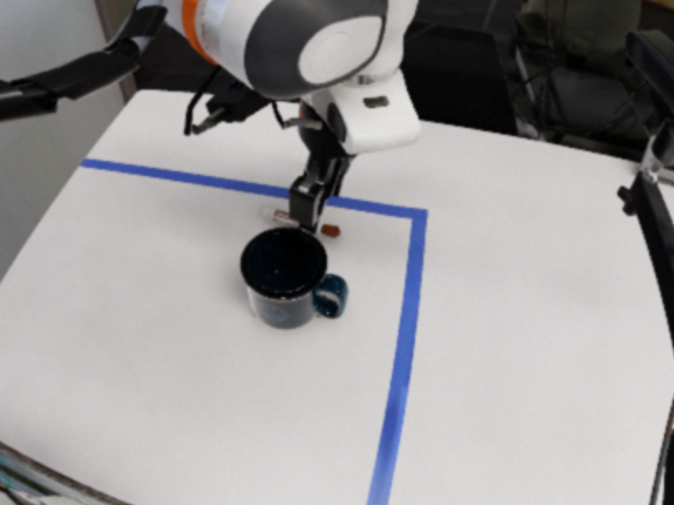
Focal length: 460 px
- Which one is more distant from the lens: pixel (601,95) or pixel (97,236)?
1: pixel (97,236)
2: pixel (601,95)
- 2
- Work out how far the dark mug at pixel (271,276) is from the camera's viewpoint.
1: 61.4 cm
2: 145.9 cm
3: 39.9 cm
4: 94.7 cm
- 1
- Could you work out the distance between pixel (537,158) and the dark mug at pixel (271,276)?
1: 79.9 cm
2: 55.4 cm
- 2
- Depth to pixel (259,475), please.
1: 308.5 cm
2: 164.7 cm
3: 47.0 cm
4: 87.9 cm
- 3
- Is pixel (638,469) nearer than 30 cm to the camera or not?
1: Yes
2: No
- 2
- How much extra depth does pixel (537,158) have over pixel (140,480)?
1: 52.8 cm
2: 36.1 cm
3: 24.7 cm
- 2
